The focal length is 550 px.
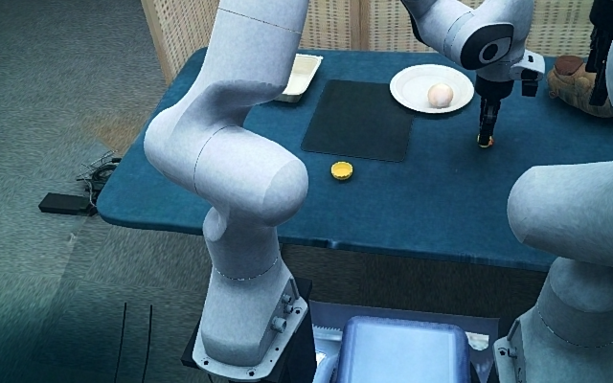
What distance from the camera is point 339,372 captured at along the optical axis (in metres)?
0.872

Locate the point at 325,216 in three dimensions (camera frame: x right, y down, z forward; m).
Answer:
(0.039, 0.052, 1.132)

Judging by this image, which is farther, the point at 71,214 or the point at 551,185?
the point at 71,214

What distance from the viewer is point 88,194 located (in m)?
2.263

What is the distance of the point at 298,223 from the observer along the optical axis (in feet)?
3.691

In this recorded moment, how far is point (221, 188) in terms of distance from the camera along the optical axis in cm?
68.5

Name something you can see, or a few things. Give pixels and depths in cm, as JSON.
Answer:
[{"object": "dark grey mat", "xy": [357, 107], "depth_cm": 138.0}, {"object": "black rectangular box", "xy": [69, 202], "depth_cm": 222.5}]

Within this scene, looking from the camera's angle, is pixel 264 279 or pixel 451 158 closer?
pixel 264 279

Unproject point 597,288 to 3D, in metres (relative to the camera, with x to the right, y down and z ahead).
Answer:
(0.356, 0.119, 0.671)

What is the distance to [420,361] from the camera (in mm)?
861

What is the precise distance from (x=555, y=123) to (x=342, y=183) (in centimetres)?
52.9

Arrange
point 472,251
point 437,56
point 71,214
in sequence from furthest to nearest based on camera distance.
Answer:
point 71,214, point 437,56, point 472,251

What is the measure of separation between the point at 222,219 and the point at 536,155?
79.1 centimetres

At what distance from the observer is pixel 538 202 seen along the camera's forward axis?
23.79 inches

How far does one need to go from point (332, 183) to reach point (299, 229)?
0.147 m

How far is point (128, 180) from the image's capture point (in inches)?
49.56

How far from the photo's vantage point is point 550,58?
1.471m

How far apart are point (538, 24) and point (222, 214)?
1390mm
